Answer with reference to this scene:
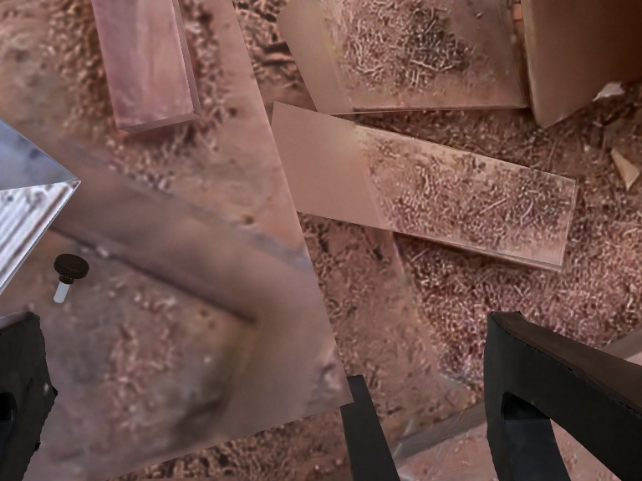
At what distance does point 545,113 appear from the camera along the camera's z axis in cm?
108.3

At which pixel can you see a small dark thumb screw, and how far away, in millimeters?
(78, 265), 323 millimeters

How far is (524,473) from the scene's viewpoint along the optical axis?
0.298 feet

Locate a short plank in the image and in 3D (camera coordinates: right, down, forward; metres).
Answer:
[331, 150], at (0.017, -0.142, 1.056)

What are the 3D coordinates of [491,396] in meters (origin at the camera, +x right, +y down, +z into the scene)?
(0.026, 0.024, 0.102)

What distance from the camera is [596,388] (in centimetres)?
6.6

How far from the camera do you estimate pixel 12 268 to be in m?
0.32

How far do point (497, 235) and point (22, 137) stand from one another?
85.4cm

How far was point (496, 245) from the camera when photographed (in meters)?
1.06

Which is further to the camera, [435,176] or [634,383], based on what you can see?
[435,176]

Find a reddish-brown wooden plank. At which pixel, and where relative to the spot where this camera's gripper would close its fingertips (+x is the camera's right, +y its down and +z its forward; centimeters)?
(136, 58), offset (-7.9, -10.4, 21.0)

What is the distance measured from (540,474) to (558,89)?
106.0cm

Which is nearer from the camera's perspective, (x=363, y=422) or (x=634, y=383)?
(x=634, y=383)

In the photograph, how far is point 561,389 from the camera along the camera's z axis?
75 millimetres

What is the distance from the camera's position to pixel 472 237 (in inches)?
41.82

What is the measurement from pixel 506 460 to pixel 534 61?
1.00 m

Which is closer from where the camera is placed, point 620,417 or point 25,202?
point 620,417

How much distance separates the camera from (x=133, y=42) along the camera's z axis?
1.041ft

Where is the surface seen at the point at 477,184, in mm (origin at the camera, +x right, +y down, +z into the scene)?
(249, -88, 1061)
